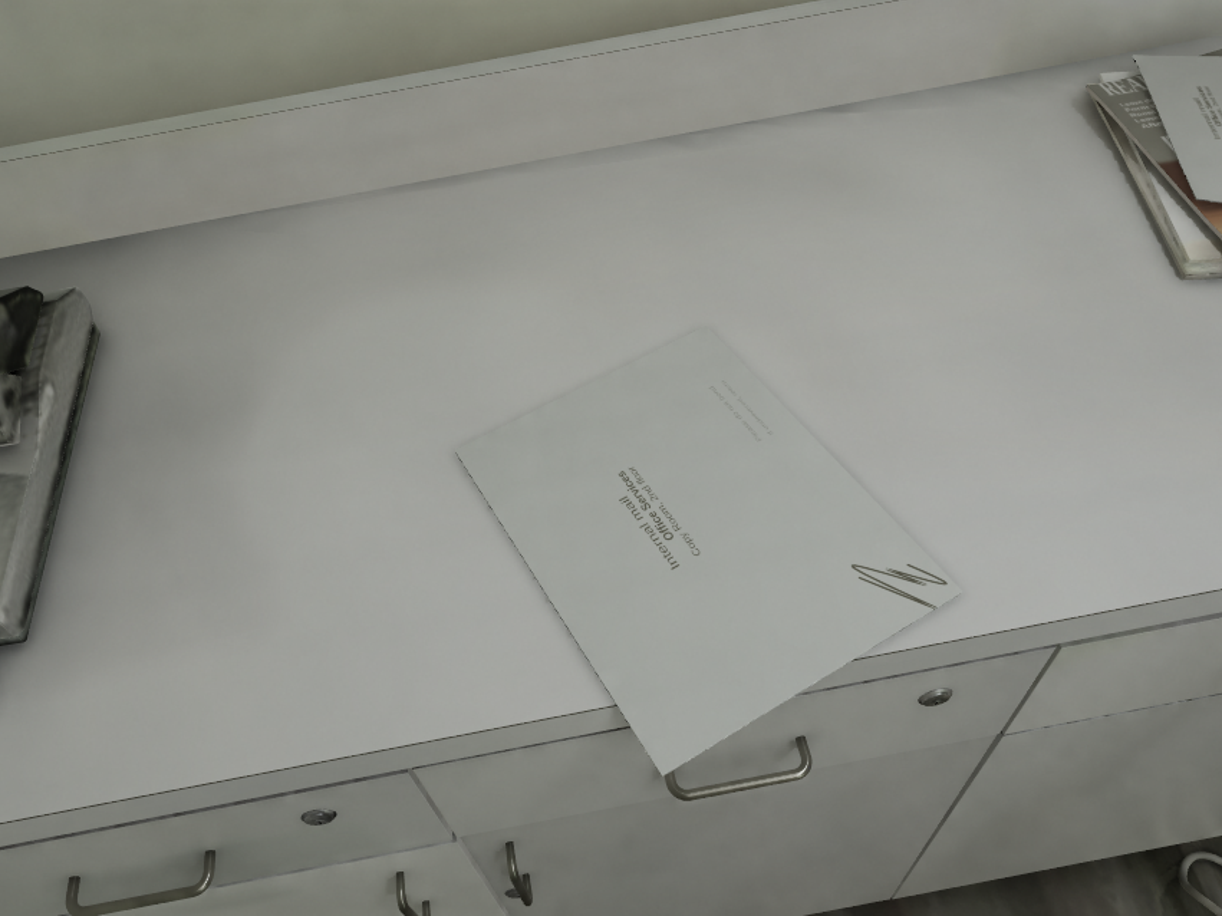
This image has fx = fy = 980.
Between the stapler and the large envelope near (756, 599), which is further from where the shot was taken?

The stapler is the more distant one.

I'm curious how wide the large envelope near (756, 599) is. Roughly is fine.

Close to 0.23 m.

